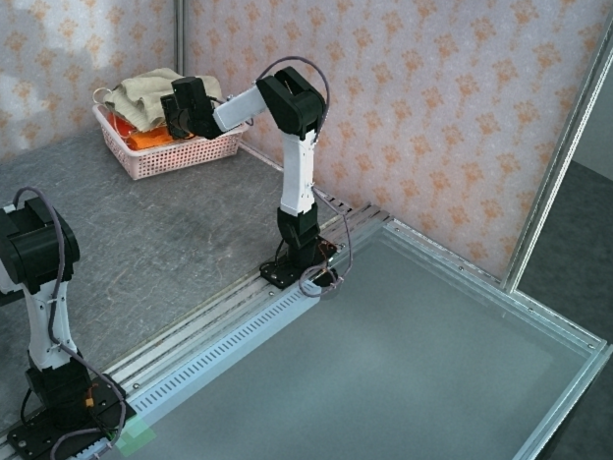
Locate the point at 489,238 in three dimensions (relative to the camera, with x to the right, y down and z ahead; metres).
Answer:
(0.427, 0.019, 1.601)

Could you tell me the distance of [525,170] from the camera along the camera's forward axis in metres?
1.464

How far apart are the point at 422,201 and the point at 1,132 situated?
1075 mm

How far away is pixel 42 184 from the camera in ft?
5.581

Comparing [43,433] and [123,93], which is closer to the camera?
[43,433]

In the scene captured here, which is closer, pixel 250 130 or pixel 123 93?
pixel 123 93

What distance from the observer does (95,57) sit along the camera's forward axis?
6.071 feet

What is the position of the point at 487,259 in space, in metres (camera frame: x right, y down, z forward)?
(0.430, 0.071, 1.631)

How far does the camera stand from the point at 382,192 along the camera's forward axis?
1.766m

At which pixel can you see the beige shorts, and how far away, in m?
(128, 100), 1.816 m

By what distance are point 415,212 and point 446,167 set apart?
0.169 meters

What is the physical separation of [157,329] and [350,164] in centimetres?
69.8

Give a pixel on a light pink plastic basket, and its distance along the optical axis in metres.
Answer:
(131, 159), 1.701 metres

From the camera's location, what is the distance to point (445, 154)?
1585 millimetres

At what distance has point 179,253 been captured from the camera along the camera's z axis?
5.127 feet

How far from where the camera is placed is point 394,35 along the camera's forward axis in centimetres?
154.2

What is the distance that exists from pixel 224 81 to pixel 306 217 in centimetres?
69.1

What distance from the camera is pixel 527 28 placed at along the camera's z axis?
1331 mm

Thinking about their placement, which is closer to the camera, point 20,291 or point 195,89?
point 20,291
